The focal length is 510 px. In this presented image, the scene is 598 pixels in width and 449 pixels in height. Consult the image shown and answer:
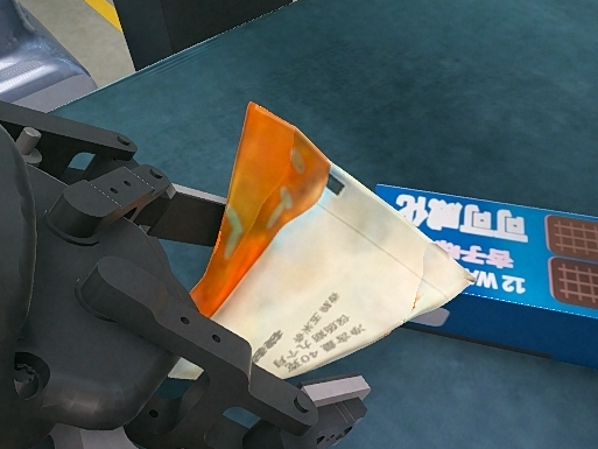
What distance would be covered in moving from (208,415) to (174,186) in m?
0.09

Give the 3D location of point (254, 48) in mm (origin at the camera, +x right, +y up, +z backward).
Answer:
(-33, 132, -379)

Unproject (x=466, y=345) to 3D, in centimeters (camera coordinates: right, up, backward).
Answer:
(8.0, -5.8, -23.8)

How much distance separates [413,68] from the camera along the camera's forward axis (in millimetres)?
364

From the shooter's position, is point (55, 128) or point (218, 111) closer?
point (55, 128)

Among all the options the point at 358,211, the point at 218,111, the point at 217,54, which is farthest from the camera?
the point at 217,54

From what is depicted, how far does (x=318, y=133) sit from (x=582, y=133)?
0.17 metres

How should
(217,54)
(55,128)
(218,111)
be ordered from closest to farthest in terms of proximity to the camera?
(55,128), (218,111), (217,54)

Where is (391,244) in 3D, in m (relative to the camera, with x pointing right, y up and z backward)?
(0.034, -0.007, -0.185)

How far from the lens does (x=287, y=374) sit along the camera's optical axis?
17.9 cm

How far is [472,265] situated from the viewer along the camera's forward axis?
21.1cm

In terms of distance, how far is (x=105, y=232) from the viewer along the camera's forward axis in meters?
0.14

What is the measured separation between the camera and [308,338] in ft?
0.60

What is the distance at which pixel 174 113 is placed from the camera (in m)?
0.34

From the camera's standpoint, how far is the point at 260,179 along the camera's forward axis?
0.20 m

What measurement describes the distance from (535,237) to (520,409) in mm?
76

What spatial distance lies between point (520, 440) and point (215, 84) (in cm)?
28.2

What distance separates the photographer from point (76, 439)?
0.10m

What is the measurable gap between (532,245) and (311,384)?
12.5 centimetres

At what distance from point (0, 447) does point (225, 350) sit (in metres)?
0.05

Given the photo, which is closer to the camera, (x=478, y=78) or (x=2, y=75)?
(x=478, y=78)

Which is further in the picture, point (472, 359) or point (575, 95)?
point (575, 95)

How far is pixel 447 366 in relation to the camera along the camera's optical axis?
232mm
